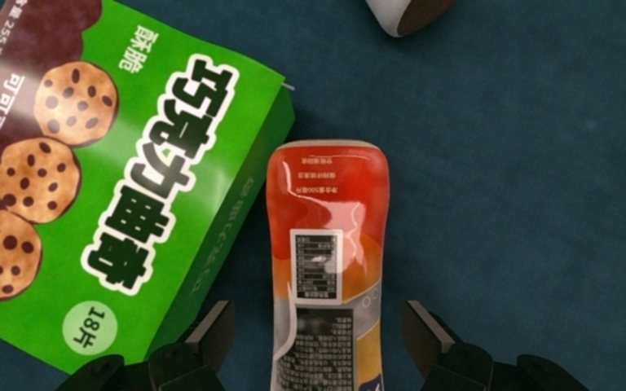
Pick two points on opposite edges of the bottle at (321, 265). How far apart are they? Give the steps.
Physical span ≈ 5.1 cm
Opposite edges: (272, 265), (382, 265)
Apparent span = 382 - 272 = 110 px
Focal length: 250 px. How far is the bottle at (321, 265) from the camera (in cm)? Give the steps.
Depth = focal length · physical span / apparent span = 250 · 5.1 / 110 = 11.6 cm
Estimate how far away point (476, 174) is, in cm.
16.8
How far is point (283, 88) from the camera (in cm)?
12.0
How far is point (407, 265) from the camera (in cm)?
16.6
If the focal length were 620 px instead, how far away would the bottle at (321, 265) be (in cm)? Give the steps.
Depth = focal length · physical span / apparent span = 620 · 5.1 / 110 = 28.7 cm
